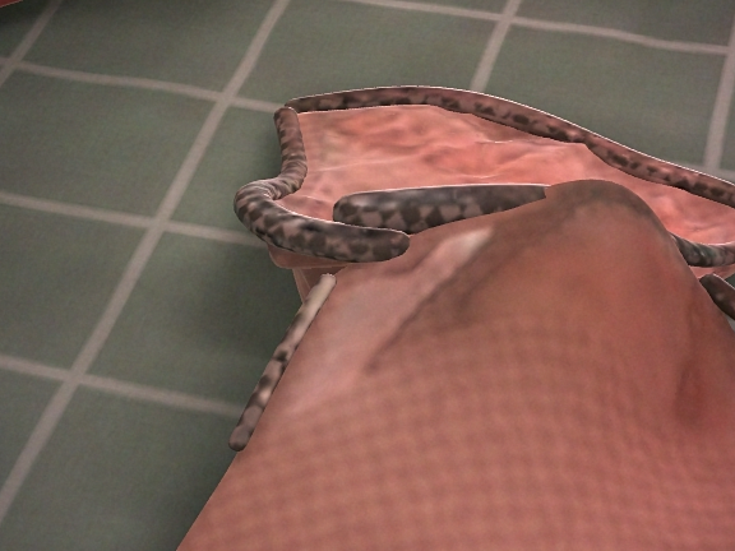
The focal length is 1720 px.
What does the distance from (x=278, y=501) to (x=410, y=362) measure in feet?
0.090

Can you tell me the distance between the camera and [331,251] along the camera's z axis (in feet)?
0.834

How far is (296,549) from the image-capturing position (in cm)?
22.4

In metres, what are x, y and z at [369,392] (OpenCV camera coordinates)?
(0.000, 0.016, 0.238)

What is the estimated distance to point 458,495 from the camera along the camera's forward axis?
230 millimetres

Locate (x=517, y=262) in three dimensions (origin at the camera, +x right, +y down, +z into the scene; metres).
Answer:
(0.022, -0.002, 0.249)

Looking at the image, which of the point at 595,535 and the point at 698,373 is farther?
the point at 698,373

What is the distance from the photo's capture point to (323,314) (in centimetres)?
25.0

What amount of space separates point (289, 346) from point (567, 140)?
0.090m

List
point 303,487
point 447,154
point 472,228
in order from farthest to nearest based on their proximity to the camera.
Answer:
1. point 447,154
2. point 472,228
3. point 303,487

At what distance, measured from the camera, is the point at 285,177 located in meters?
0.290

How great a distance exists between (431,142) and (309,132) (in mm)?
23

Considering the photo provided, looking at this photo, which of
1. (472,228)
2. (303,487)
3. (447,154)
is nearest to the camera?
(303,487)

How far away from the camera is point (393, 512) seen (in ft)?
0.745

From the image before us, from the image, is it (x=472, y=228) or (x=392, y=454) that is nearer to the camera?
(x=392, y=454)

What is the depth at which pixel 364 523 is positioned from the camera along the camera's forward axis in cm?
22.6

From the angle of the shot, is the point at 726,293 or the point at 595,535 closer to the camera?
the point at 595,535

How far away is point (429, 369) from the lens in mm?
239

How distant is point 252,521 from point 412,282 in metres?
0.044

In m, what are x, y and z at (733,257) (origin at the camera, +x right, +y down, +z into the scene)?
(0.059, -0.003, 0.280)

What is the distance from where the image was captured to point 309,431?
0.236 meters
